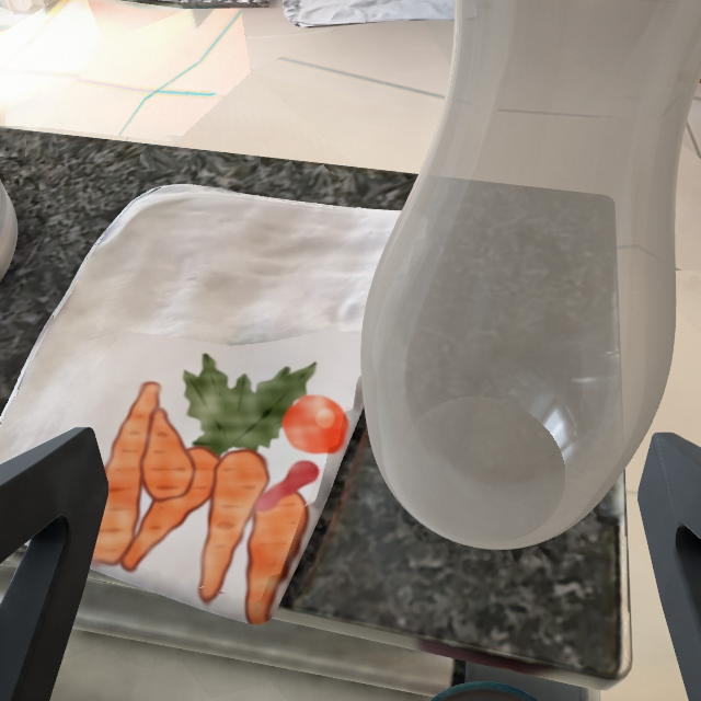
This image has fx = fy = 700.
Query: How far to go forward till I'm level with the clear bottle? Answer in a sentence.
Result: The forward offset of the clear bottle from the gripper's fingertips along the gripper's axis is 58 mm.
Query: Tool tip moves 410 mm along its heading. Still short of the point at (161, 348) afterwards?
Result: No
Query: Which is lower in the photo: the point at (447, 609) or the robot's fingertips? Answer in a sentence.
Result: In the photo, the point at (447, 609) appears lower than the robot's fingertips.
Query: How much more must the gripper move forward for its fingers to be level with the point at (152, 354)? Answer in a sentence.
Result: Ignoring sideways offset, the point at (152, 354) is ahead of the fingertips along the gripper's pointing direction by 170 mm.
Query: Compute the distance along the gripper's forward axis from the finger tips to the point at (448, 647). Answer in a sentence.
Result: The approach-axis offset between the TCP and the point at (448, 647) is 73 mm.
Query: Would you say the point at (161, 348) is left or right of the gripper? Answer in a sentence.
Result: The lateral correction needed for the point at (161, 348) is to the left.
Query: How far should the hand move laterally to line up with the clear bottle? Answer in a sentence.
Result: The TCP must translate sideways to align with the clear bottle, by 33 mm right.
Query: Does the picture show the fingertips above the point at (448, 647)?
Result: Yes.
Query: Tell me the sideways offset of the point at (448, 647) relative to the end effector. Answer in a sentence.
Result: The side-to-side move that centers the gripper on the point at (448, 647) is 30 mm right.
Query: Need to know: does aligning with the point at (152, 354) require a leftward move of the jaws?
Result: Yes
